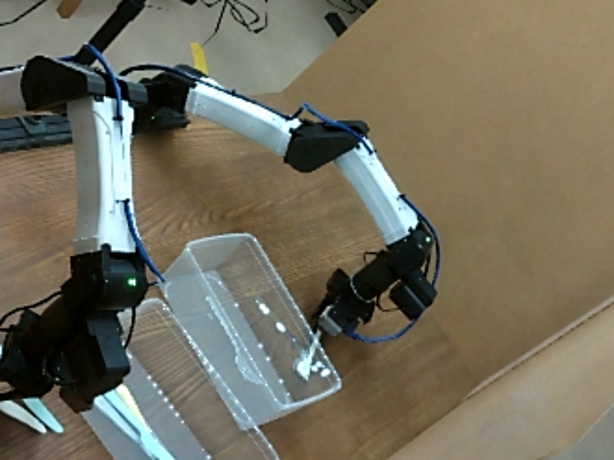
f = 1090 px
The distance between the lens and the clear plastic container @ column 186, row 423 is 1.6 m.
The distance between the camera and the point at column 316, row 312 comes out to 2.0 m.
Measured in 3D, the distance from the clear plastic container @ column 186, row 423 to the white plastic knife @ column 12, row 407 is 0.3 m.
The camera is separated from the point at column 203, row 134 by 2.2 m.
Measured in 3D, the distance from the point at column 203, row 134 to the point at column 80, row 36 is 1.5 m.
